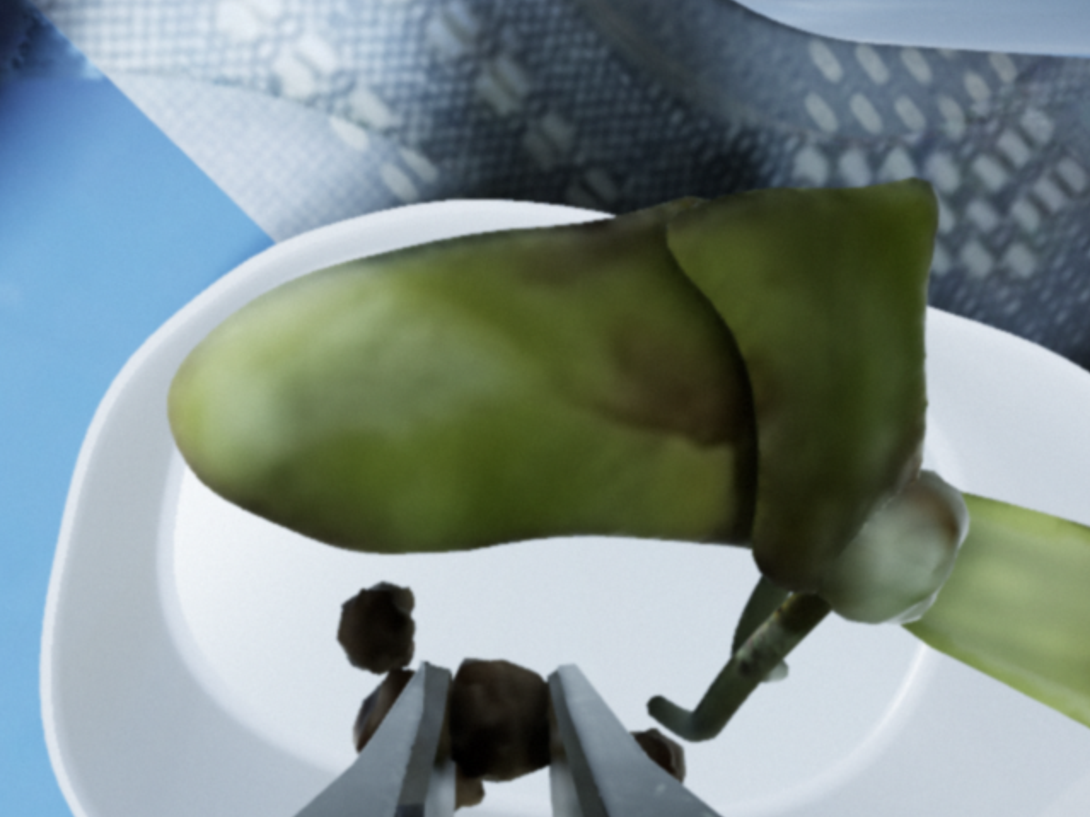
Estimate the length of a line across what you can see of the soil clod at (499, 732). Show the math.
True size ≈ 1.8 cm
Edges: (499, 660), (499, 782)
Size in the image = 782 - 660 = 122 px
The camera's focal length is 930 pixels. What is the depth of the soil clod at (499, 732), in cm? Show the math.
Distance = focal length · true size / size in the image = 930 · 1.8 / 122 = 13.7 cm
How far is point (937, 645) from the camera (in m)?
0.116
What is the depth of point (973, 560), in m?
0.113
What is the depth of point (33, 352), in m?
0.156
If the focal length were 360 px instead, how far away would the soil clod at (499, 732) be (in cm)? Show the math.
Distance = focal length · true size / size in the image = 360 · 1.8 / 122 = 5.3 cm
